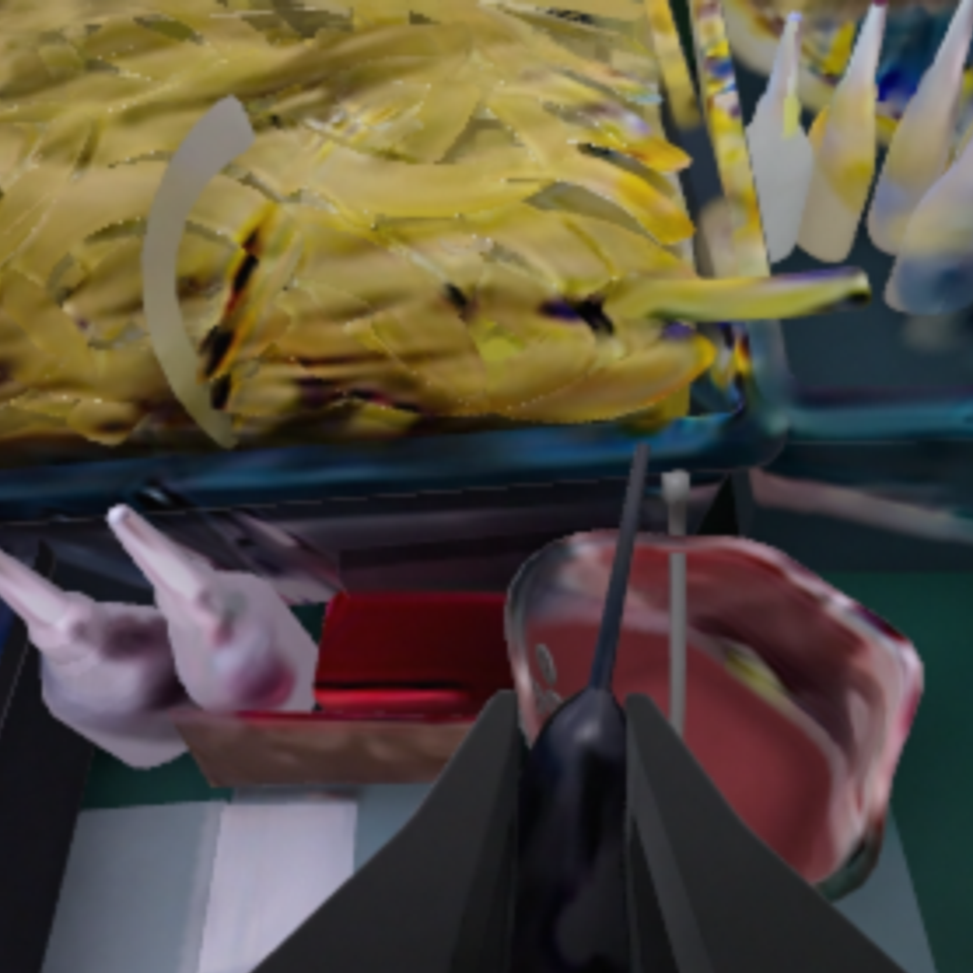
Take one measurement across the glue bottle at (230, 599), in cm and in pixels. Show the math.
Real size ≈ 3.0 cm
Edges: (168, 628), (269, 582)
Size in pixels = √((269 − 168)² + (628 − 582)²) = 111 px
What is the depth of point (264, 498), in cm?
18.4
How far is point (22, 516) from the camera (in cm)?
18.5
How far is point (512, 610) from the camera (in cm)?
17.5
